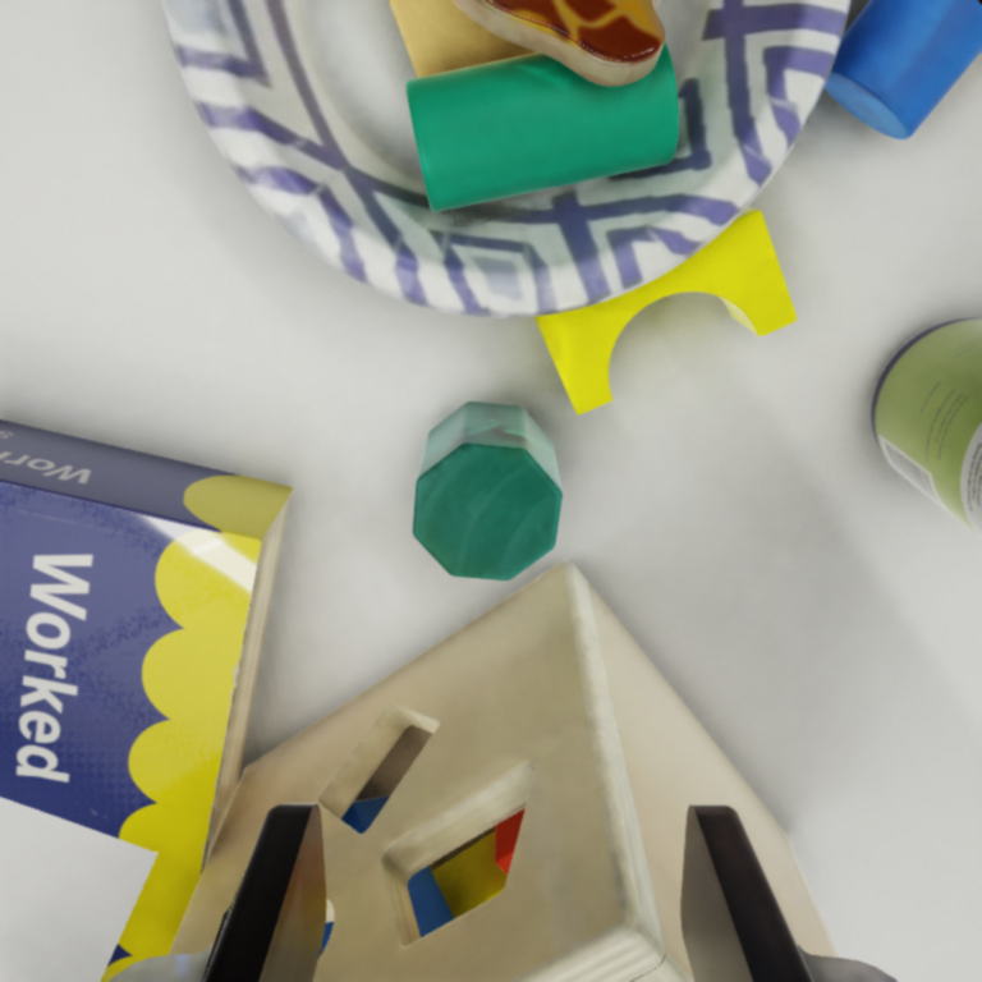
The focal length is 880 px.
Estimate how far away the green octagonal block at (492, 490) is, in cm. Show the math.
Real size ~ 3.8 cm
Endpoints: (415, 484), (562, 497)
Size in pixels = sqrt((562 - 415)**2 + (497 - 484)**2) = 148 px
Depth = focal length * real size / size in pixels = 880 * 3.8 / 148 = 22.6 cm
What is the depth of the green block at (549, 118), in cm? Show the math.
Real size ~ 5.9 cm
Endpoints: (416, 146), (677, 92)
Size in pixels = sqrt((677 - 416)**2 + (146 - 92)**2) = 267 px
Depth = focal length * real size / size in pixels = 880 * 5.9 / 267 = 19.4 cm
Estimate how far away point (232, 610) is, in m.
0.238
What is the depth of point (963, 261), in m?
0.246
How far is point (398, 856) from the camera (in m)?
0.212
